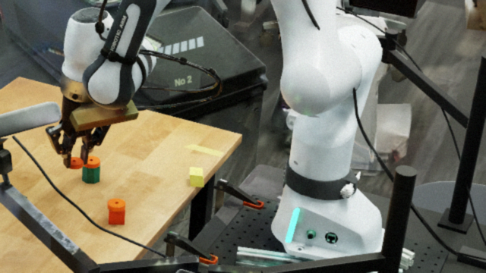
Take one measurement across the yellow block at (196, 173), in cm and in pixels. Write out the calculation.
Physical size ≈ 4.1 cm
Edges: (196, 167), (196, 186)
Size in pixels = 186 − 167 = 19 px
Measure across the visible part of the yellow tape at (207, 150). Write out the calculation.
Physical size ≈ 8.7 cm
Edges: (188, 146), (224, 155)
Size in pixels = √((224 − 188)² + (155 − 146)²) = 37 px
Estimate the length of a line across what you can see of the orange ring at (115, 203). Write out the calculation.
Physical size ≈ 3.7 cm
Edges: (107, 205), (125, 205)
Size in pixels = 125 − 107 = 18 px
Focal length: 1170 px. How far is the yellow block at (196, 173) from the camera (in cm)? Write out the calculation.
Depth = focal length × physical size ÷ size in pixels = 1170 × 4.1 ÷ 19 = 252.5 cm
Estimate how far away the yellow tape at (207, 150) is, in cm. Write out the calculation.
Depth = focal length × physical size ÷ size in pixels = 1170 × 8.7 ÷ 37 = 275.1 cm
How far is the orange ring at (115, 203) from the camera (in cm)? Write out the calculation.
Depth = focal length × physical size ÷ size in pixels = 1170 × 3.7 ÷ 18 = 240.5 cm
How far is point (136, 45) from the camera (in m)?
2.113
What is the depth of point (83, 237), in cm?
230.8
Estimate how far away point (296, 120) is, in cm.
208.1
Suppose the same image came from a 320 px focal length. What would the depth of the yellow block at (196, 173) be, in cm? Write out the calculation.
Depth = focal length × physical size ÷ size in pixels = 320 × 4.1 ÷ 19 = 69.1 cm
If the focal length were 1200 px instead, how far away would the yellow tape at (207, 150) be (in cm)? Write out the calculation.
Depth = focal length × physical size ÷ size in pixels = 1200 × 8.7 ÷ 37 = 282.2 cm
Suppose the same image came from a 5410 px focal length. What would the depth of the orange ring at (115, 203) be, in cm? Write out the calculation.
Depth = focal length × physical size ÷ size in pixels = 5410 × 3.7 ÷ 18 = 1112.1 cm
